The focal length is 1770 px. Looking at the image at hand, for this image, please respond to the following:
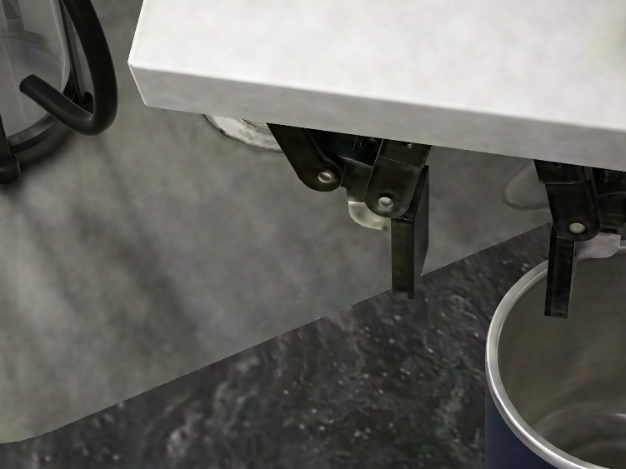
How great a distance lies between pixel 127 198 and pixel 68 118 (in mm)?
59

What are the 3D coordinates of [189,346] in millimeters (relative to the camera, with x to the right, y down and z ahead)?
(-59, 54, 852)

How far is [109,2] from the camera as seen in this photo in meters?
1.019

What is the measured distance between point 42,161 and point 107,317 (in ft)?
0.382

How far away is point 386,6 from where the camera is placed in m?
0.332

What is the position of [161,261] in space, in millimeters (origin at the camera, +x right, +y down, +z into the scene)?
(-76, 14, 889)

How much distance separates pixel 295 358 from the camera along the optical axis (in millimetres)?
661

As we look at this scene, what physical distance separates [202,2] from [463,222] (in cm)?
56.6

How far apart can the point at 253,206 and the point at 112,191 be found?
0.076m

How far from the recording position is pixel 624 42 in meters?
0.324

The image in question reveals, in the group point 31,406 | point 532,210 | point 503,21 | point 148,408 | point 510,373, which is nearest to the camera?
point 503,21

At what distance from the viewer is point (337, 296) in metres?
0.866

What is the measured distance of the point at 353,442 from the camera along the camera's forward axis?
24.98 inches

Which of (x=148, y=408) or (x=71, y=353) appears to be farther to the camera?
(x=71, y=353)

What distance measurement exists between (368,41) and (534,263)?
0.364 meters

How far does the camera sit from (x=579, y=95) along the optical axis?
321 mm

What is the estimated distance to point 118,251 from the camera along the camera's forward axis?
2.934 ft

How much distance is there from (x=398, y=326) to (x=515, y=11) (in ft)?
1.138

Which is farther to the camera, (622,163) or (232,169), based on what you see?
(232,169)

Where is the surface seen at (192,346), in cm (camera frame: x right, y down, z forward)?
(-5.8, 5.4, 85.1)

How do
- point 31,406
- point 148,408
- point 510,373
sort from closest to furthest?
1. point 510,373
2. point 148,408
3. point 31,406

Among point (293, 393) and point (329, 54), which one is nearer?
point (329, 54)

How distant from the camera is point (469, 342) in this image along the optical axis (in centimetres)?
66.0
